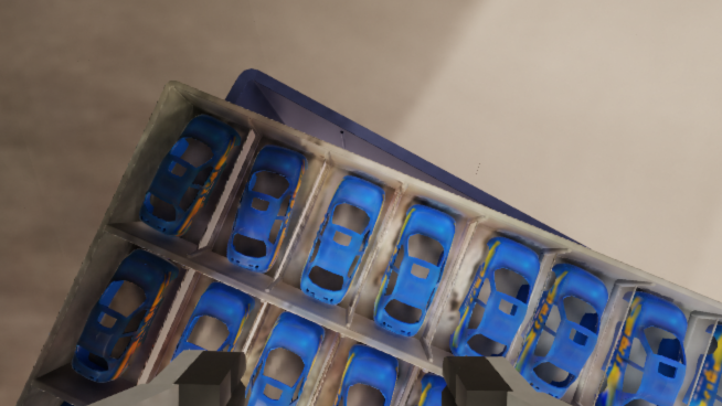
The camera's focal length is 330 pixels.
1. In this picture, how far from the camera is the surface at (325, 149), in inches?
12.4 inches.
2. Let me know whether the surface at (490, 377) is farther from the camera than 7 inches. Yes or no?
No.
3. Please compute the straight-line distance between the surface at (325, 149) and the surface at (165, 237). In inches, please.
7.2 inches.
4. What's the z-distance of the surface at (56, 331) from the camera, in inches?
11.9 inches.
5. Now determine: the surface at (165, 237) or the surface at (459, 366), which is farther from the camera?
The surface at (165, 237).
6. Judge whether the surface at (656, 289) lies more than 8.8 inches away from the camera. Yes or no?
Yes.
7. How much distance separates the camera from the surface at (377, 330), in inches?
12.8 inches.
